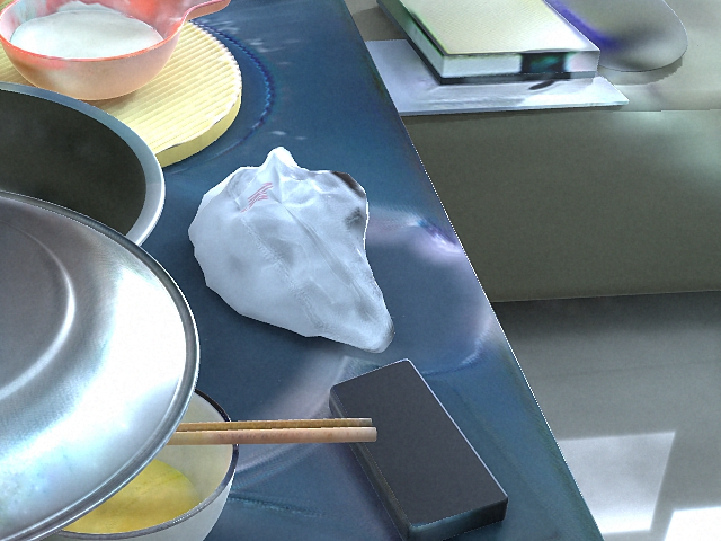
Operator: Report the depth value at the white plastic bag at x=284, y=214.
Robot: About 107.7 centimetres
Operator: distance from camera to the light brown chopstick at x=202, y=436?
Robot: About 82.7 centimetres
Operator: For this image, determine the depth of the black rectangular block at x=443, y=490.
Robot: About 90.7 centimetres
